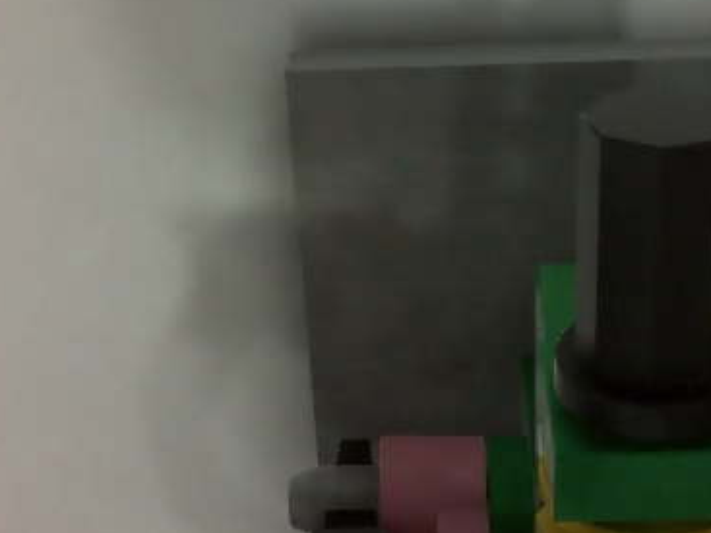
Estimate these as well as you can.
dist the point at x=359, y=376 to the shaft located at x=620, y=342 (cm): 12
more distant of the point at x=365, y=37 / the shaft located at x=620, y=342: point at x=365, y=37
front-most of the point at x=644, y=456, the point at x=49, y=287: point at x=644, y=456
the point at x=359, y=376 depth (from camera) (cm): 27
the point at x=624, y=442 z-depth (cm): 15
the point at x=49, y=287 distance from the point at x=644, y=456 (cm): 15
